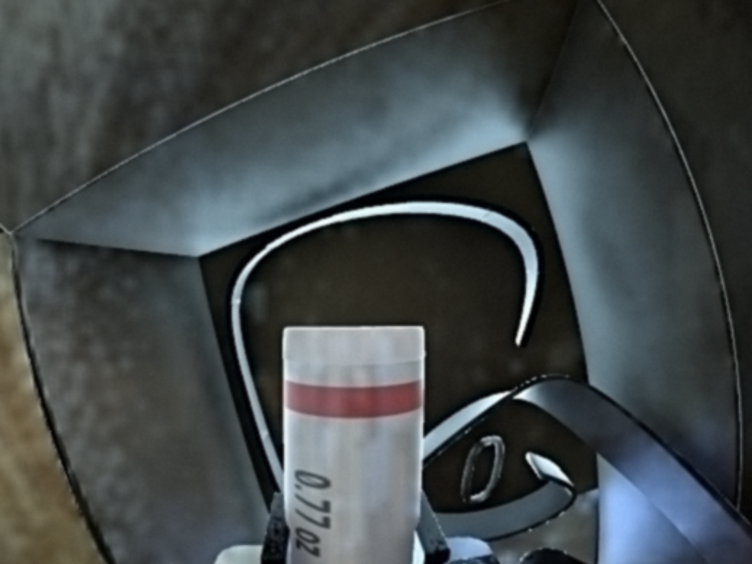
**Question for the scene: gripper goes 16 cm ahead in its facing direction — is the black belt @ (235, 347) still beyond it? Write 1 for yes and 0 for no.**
0

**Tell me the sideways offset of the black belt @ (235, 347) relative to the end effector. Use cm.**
5.6 to the left

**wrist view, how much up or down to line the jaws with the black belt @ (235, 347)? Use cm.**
4.5 up

